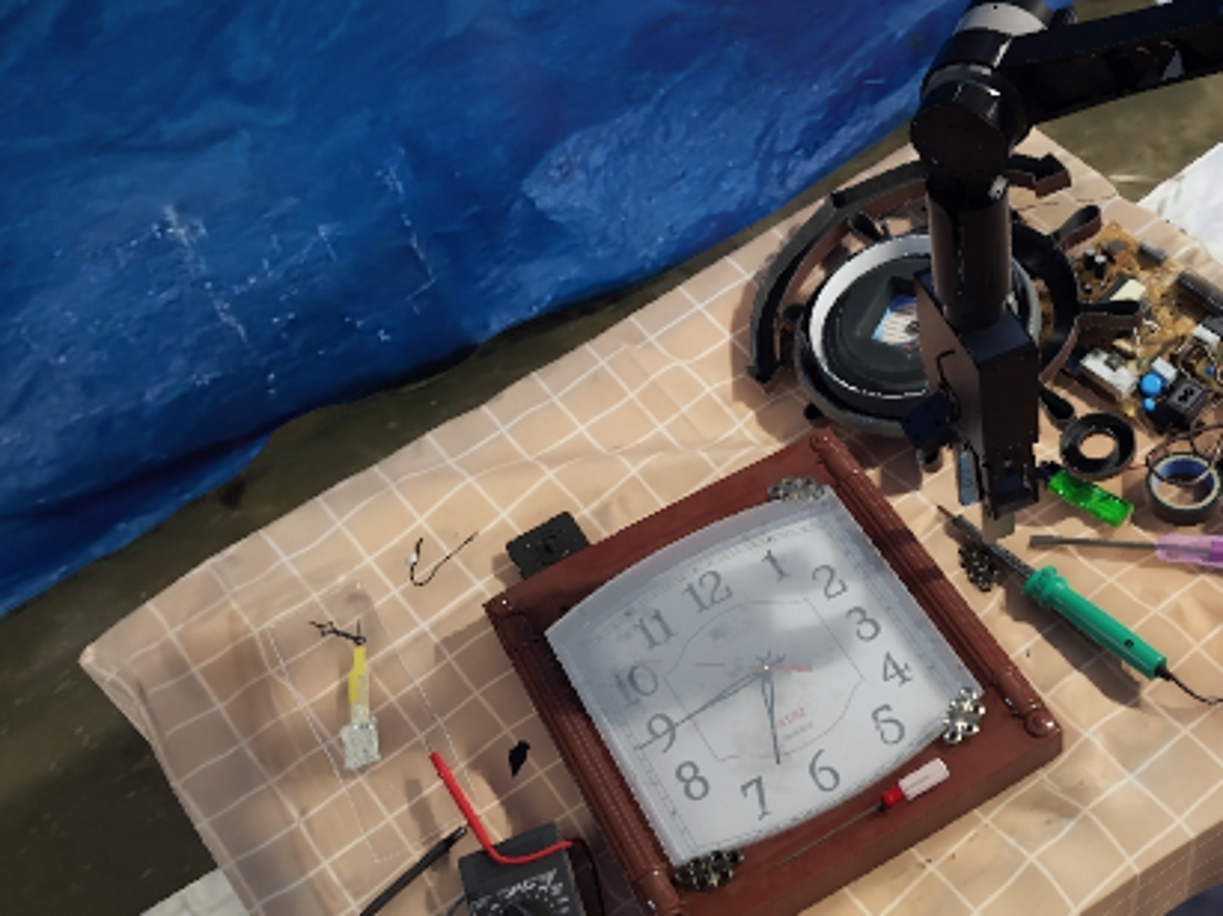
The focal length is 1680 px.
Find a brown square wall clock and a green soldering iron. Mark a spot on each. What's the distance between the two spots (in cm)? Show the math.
Brown square wall clock: at (837, 667), depth ≈ 116.5 cm
Green soldering iron: at (1087, 617), depth ≈ 118.0 cm
Offset across the image ≈ 17.9 cm
Depth offset = 118.0 − 116.5 = 1.5 cm
Total distance = √(offset across the image² + depth offset²) = √(17.9² + 1.5²) = 18.0 cm
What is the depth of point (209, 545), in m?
2.063
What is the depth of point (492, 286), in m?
2.167
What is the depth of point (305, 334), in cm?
211.5
